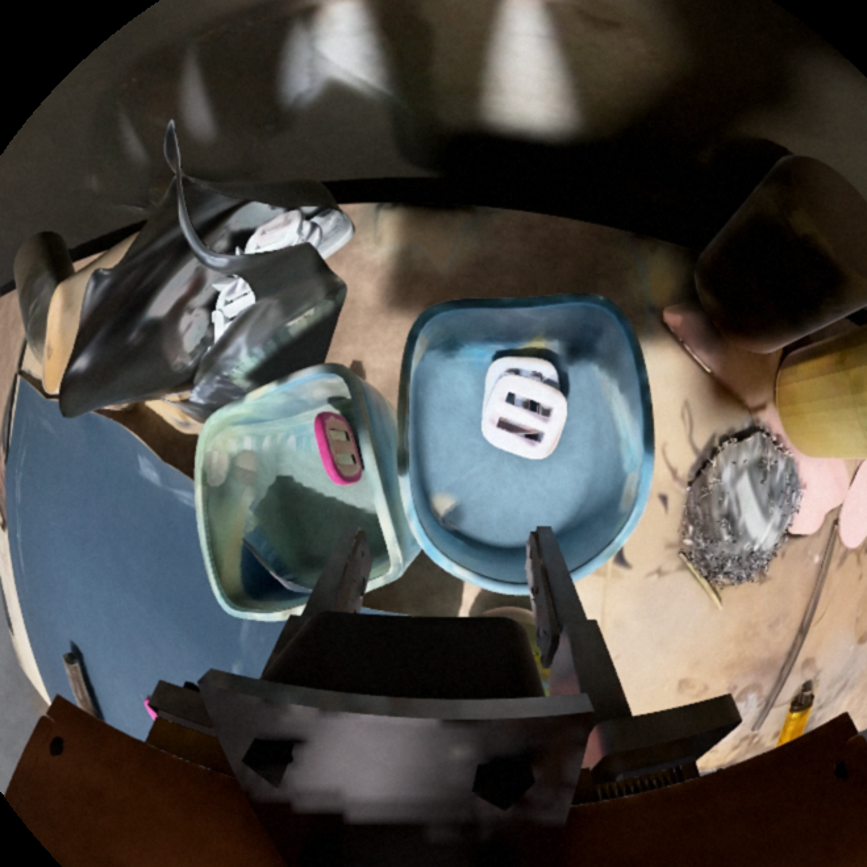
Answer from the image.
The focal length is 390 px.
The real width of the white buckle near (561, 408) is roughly four centimetres.
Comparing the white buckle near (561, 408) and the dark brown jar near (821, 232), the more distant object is the white buckle.
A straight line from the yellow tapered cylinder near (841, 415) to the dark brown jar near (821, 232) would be nine centimetres long.
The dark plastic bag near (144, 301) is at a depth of fifteen centimetres.
